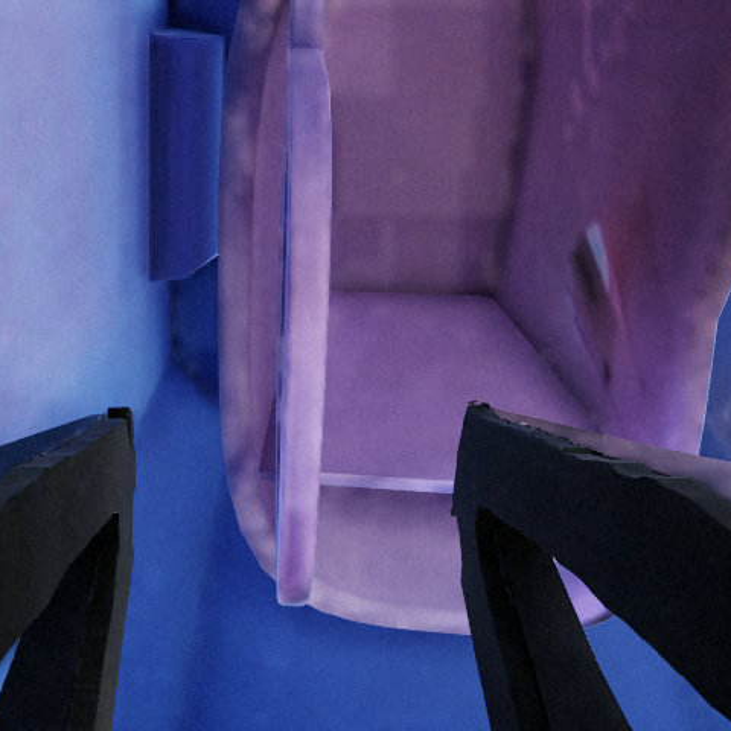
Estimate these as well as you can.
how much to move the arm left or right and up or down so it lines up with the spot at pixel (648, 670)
Move 13.5 cm to the right and 17.2 cm down to align with the spot at pixel (648, 670).
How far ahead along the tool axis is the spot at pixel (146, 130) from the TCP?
Roughly 21.9 cm.
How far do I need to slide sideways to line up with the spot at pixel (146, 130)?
Estimate: 4.5 cm to the left.
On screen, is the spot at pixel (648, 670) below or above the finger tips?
In the frame, the spot at pixel (648, 670) is below the finger tips.
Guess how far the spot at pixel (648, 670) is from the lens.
28.7 cm from the camera.
